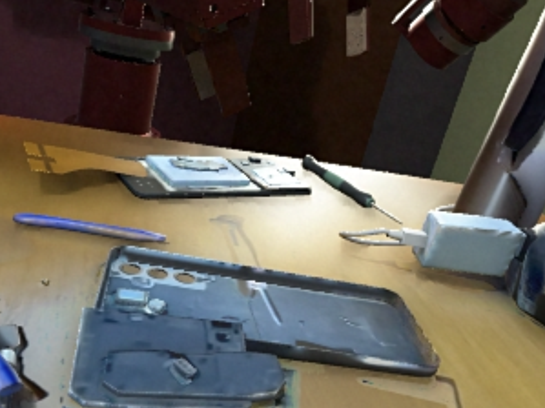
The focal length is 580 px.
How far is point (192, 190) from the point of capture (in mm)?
445

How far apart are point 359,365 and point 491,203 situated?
0.841ft

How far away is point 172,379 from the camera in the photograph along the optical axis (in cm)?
23.5

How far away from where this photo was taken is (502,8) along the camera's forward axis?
0.600m

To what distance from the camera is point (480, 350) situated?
1.091ft

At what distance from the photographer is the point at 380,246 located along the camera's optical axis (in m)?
0.438

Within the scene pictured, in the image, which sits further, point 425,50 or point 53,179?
point 425,50

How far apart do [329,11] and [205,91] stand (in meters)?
1.984

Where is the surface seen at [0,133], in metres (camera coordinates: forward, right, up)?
(0.471, -0.224, 0.058)

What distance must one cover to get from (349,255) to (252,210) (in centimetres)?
8.3

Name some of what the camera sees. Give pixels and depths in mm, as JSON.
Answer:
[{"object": "phone back cover", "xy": [250, 294], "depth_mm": 325}, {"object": "dark flat phone component", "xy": [155, 381], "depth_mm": 232}]

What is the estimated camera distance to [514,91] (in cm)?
47.4

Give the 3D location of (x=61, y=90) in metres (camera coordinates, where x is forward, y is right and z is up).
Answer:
(1.120, -0.413, 0.222)

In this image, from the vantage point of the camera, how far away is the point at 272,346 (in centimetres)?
27.4

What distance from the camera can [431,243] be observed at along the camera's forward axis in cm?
38.0

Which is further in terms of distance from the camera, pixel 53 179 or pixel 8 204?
pixel 53 179

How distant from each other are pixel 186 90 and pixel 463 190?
0.794m
